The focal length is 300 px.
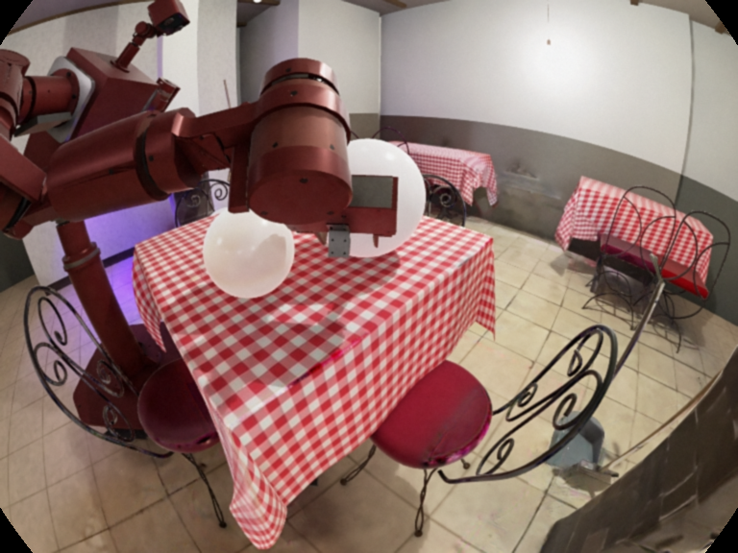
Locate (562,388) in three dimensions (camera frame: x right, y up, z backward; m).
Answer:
(0.293, -0.170, -0.367)

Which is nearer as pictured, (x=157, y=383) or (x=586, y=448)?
(x=157, y=383)

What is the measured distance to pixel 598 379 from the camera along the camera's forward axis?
0.912 ft

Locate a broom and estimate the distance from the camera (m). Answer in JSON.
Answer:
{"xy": [578, 479], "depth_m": 0.661}

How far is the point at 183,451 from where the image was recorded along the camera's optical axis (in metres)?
0.473

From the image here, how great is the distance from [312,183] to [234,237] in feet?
0.886

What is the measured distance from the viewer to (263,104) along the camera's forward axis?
144 millimetres

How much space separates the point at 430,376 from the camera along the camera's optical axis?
0.635 meters

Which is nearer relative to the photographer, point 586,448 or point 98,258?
point 98,258

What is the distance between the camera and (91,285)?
2.082ft

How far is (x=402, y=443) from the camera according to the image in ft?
1.628

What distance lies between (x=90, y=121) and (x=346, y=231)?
2.174 ft

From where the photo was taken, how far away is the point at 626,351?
2.265ft

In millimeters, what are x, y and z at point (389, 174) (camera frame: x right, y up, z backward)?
(31, 154, -432)

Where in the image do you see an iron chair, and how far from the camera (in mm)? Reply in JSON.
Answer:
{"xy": [175, 411], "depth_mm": 516}

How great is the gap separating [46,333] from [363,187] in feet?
2.055

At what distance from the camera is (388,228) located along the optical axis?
36.0cm

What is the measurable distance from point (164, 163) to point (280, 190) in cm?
8.0

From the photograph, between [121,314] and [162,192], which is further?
[121,314]
